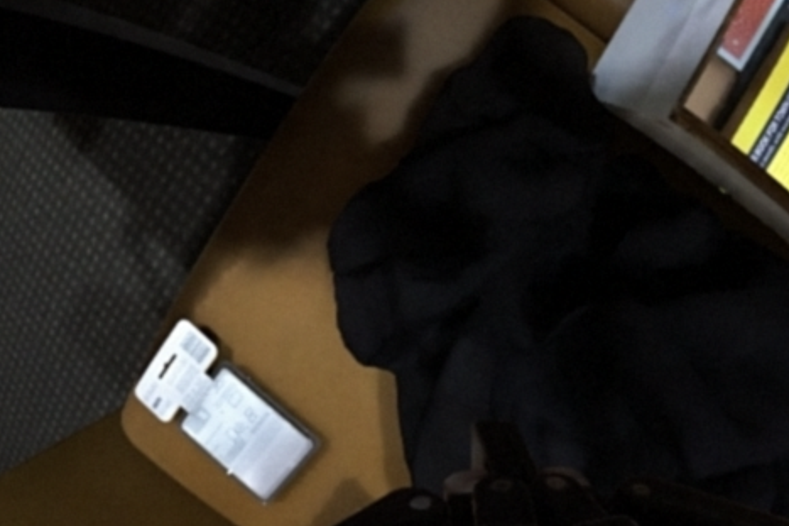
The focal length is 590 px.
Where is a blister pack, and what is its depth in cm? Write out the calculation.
Pixel: (242, 415)
Edges: (157, 355), (293, 476)
Apparent span = √((293 − 157)² + (476 − 355)²) = 182 px
True span ≈ 16.8 cm
Depth = focal length × true span / apparent span = 590 × 16.8 / 182 = 54.5 cm
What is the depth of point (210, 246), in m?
0.528
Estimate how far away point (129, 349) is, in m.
1.101
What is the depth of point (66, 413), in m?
1.187
